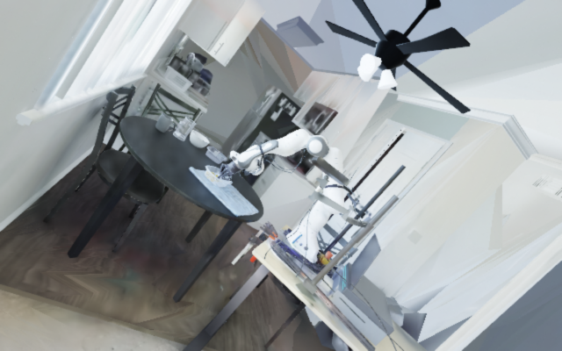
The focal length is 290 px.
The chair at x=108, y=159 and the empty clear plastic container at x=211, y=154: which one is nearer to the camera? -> the chair
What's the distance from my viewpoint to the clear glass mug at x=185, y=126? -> 6.8 ft
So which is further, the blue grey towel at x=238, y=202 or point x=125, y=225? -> point x=125, y=225
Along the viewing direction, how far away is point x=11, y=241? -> 4.7 ft
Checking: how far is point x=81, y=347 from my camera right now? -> 4.1 ft
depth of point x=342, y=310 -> 4.6 ft
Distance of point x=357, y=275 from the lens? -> 4.7 ft
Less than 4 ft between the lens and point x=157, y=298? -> no
